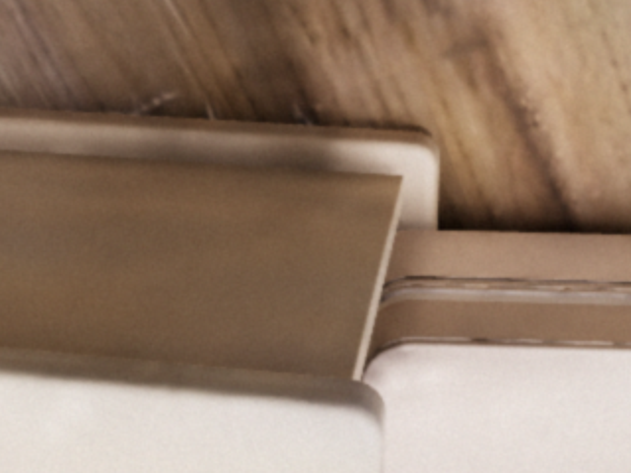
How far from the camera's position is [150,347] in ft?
0.734

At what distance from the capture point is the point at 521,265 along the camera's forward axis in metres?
0.274

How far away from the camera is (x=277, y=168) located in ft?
0.947

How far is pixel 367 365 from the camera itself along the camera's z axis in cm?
25.0

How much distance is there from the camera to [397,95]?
285 mm

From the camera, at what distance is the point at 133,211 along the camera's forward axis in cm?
27.1

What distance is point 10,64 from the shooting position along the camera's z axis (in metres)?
0.300

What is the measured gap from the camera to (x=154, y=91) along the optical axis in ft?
0.972

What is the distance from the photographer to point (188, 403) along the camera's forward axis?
0.199m

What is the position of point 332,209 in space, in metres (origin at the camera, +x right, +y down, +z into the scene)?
(0.004, -0.006, 0.270)
